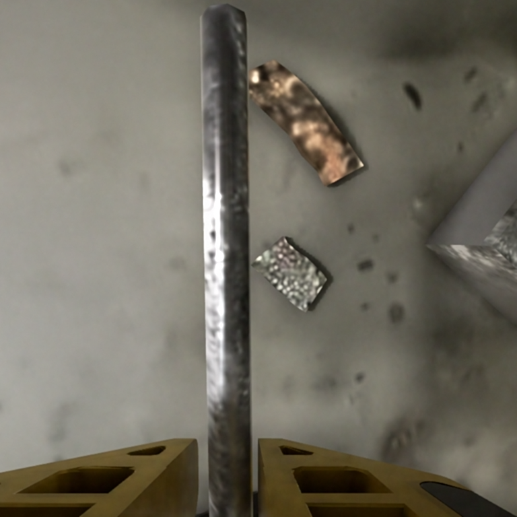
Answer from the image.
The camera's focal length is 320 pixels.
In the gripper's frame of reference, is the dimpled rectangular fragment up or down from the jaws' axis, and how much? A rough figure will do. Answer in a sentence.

Looking through the wrist camera, the vertical separation between the gripper's forward line and the dimpled rectangular fragment is 0.04 metres up.

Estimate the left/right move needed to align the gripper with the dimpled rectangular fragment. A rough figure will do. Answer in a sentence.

The left/right displacement of the dimpled rectangular fragment relative to the tool tip is 0.02 metres right.

